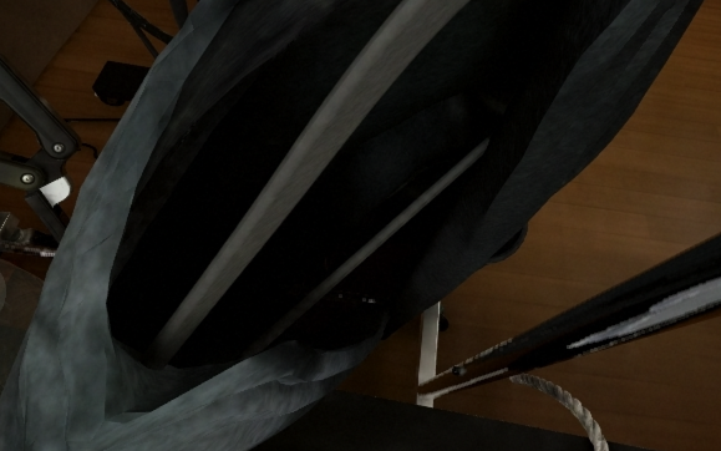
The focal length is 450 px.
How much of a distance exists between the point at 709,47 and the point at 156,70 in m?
1.567

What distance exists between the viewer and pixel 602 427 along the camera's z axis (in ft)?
2.581

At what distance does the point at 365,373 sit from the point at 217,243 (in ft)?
2.137

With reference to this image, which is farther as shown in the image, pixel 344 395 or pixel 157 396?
pixel 344 395

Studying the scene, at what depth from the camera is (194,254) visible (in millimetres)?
192

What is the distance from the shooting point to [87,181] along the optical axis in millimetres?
104

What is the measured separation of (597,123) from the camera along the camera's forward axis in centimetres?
20.7

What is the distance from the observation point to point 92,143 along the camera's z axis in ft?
3.112

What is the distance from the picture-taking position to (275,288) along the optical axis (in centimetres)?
33.5

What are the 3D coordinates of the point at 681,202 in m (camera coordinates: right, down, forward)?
(0.718, -0.056, 0.972)

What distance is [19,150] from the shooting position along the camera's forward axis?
0.934 metres

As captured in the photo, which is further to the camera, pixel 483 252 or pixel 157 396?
pixel 483 252

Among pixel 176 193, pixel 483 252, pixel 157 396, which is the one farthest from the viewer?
pixel 483 252

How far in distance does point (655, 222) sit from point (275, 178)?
1.081m

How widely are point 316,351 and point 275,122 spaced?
0.093 m

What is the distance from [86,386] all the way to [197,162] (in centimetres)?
9.6

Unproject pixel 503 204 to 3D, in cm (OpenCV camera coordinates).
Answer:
(6.8, -1.1, 21.0)

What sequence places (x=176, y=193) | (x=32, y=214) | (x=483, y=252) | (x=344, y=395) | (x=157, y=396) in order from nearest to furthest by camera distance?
(x=157, y=396)
(x=176, y=193)
(x=483, y=252)
(x=344, y=395)
(x=32, y=214)

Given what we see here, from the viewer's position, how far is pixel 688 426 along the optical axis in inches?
31.26

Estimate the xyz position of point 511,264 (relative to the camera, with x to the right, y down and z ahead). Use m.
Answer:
(0.301, 0.072, 0.893)

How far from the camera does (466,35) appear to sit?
0.610 feet
